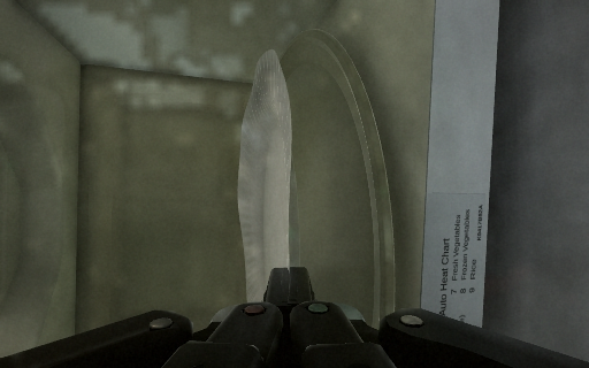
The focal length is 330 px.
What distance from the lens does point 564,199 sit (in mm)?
117

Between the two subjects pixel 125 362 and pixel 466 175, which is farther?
pixel 466 175

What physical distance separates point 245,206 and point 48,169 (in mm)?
170

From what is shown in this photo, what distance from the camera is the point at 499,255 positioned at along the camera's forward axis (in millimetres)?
141

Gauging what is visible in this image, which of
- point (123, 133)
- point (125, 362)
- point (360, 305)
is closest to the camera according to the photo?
point (125, 362)

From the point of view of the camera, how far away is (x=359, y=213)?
0.152 m

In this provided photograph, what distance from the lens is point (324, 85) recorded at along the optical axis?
0.197m

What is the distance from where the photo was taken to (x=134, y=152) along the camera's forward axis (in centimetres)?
37.3

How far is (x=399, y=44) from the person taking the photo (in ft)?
0.446

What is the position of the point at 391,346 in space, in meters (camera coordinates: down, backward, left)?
(0.030, -0.060, -0.018)

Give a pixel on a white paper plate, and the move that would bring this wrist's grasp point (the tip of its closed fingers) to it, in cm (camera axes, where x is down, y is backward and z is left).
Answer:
(276, 244), offset (0.0, -9.8, 1.0)

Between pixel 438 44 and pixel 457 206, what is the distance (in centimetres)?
5.9

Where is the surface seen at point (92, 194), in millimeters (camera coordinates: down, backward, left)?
(11, -341, 209)

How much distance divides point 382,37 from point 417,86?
0.039 metres

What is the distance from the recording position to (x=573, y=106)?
0.115 metres

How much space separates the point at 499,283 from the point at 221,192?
0.317 m

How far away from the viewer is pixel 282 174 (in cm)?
19.1

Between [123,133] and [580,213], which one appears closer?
[580,213]
